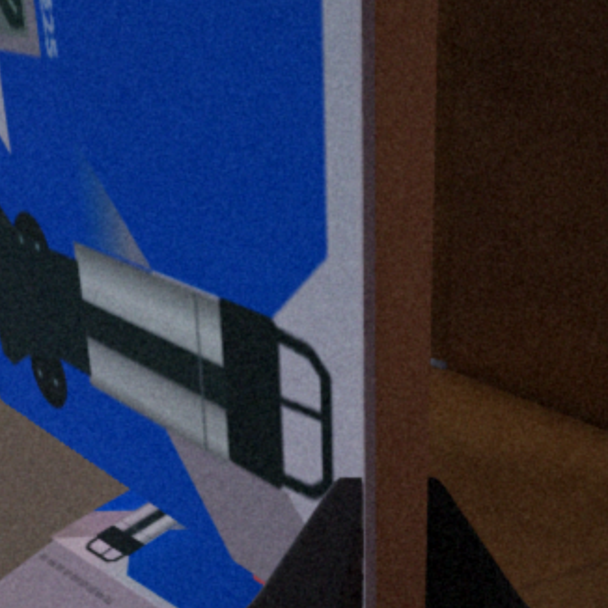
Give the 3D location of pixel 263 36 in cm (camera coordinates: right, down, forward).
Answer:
(-0.7, -4.9, 18.4)

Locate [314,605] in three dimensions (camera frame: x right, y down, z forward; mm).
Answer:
(1, 24, 80)

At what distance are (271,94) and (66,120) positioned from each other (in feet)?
0.269

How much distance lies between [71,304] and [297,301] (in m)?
0.099

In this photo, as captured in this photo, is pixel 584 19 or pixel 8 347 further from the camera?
pixel 584 19

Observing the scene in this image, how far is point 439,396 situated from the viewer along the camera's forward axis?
1.402 ft

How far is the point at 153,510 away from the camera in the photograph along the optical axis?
900mm

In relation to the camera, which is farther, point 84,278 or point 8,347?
point 8,347

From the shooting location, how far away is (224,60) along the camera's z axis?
0.195 meters

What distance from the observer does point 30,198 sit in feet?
0.906

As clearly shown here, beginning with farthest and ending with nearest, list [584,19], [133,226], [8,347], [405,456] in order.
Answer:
[584,19] → [8,347] → [133,226] → [405,456]

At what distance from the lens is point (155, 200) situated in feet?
0.745

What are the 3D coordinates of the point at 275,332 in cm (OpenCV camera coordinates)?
(-0.6, 0.6, 20.5)

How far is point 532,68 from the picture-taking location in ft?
1.325

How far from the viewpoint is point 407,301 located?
0.063 metres

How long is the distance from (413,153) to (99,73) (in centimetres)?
18.5

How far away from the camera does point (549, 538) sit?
0.926ft

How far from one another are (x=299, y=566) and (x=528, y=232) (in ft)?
1.166

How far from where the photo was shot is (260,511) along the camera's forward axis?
0.227 metres

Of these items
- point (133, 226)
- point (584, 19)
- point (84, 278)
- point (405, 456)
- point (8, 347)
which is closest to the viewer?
point (405, 456)

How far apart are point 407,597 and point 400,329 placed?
0.021 metres

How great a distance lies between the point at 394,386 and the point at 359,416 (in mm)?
126
